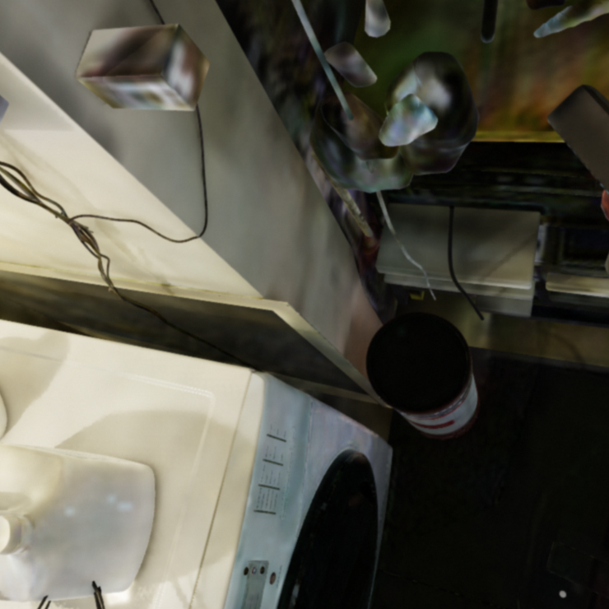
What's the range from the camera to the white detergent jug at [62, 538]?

Roughly 0.631m

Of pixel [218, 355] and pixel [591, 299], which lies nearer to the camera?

Pixel [591, 299]

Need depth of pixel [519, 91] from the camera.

Roughly 0.916m

